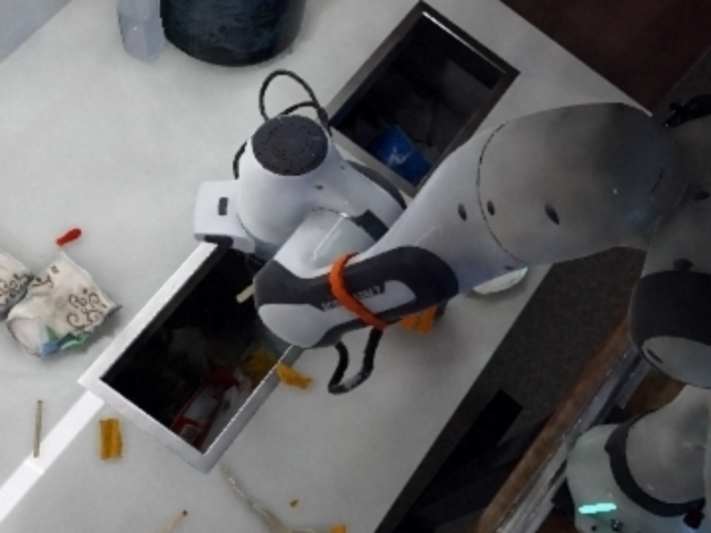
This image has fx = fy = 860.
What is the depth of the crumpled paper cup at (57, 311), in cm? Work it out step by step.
Real size ~ 11.6 cm
Opposite edges: (22, 349), (90, 277)
Apparent size = sqrt((90 - 22)**2 + (349 - 277)**2) = 99 px
Depth = focal length * real size / apparent size = 860 * 11.6 / 99 = 100.8 cm
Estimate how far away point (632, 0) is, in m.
1.206
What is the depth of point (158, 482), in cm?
100.5
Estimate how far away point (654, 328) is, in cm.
53.4
